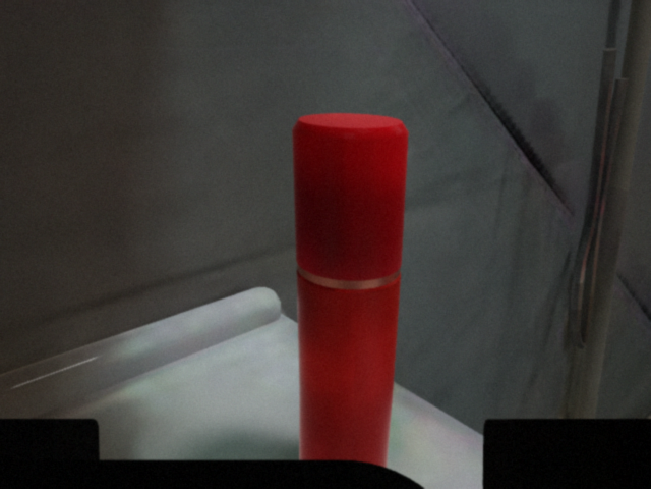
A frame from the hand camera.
Operator: How far away does the slim red bottle near (339,413) sit from the point where this was shot?
1. 0.328m
2. 0.184m
Robot: 2
Operator: Report the depth value at the thin grey tubes near (580,328).
1. 1.215m
2. 0.641m
Robot: 2
Operator: Could you figure out which of the spot at (342,165) and the spot at (323,391) is farther away?
1. the spot at (323,391)
2. the spot at (342,165)
Robot: 1
Operator: Range to the spot at (344,207)?
1. 0.158m
2. 0.106m
3. 0.072m
Robot: 1
Operator: Farther one, the spot at (4,421) or the spot at (366,400)?
1. the spot at (4,421)
2. the spot at (366,400)
Robot: 2
